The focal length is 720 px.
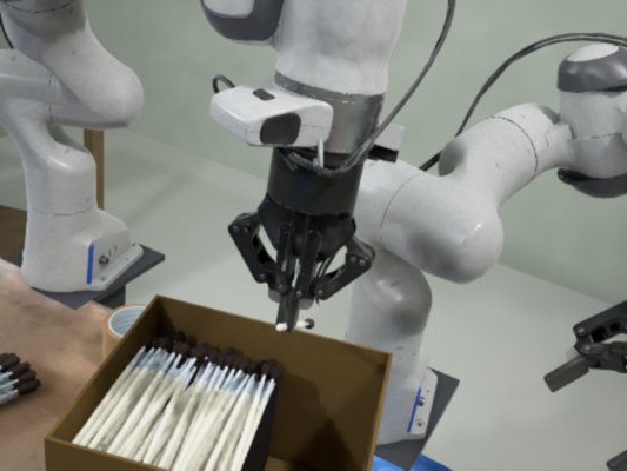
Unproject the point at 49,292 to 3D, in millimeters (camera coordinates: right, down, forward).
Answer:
(-447, 97, 1222)

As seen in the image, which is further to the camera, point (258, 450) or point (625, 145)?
point (625, 145)

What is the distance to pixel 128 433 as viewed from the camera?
2.353 feet

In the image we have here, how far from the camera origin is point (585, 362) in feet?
2.00

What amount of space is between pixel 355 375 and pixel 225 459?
222mm

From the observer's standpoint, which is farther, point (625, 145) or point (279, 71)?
point (625, 145)

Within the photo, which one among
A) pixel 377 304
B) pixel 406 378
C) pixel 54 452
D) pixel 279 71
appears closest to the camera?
pixel 279 71

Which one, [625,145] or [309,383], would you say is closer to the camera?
[309,383]

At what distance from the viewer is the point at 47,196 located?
115.6 cm

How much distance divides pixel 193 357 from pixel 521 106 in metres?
0.58

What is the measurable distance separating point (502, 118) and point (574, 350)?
0.45 m

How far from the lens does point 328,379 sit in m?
0.88

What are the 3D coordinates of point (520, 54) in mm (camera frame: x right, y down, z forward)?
(297, -259, 1024)

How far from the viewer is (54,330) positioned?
1137 mm

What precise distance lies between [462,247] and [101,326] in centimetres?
63.2

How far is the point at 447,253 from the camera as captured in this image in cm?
82.5

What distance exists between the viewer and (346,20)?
498 mm

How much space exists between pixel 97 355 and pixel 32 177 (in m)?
0.30

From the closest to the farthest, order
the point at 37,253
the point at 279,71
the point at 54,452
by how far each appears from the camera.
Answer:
the point at 279,71, the point at 54,452, the point at 37,253

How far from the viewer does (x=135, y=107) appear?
44.15 inches

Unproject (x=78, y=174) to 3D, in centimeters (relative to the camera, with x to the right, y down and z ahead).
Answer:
(-37.8, -9.7, 115.7)

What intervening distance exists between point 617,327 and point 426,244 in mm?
259

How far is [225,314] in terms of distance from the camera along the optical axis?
87.2 centimetres
